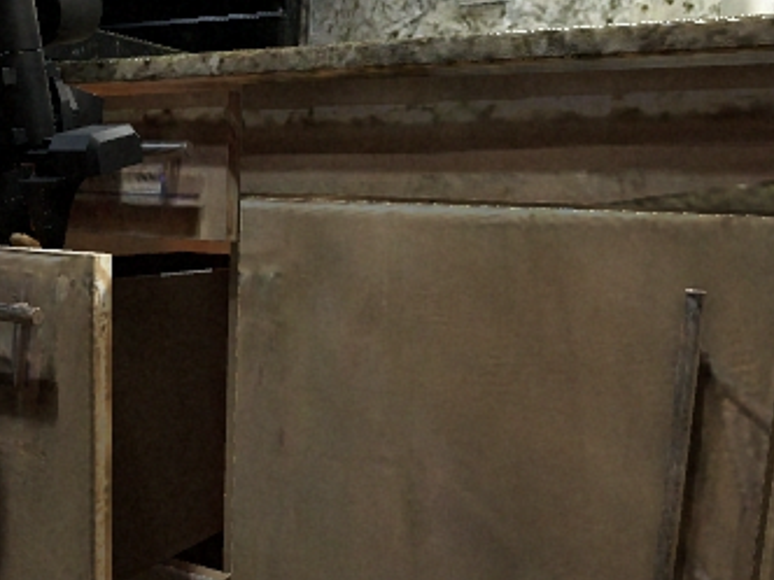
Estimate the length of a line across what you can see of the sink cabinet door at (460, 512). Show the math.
Real size ≈ 39.7 cm
Edges: (233, 504), (759, 523)
Size in pixels = sqrt((759 - 233)^2 + (523 - 504)^2) = 526 px
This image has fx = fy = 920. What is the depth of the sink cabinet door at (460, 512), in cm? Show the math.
Distance from the camera = focal length * real size / size in pixels = 920 * 39.7 / 526 = 69.4 cm
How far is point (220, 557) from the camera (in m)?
1.185
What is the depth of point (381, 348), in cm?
69.8
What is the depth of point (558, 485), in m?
0.639
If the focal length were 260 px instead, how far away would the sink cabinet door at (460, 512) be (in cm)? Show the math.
Distance from the camera = focal length * real size / size in pixels = 260 * 39.7 / 526 = 19.6 cm
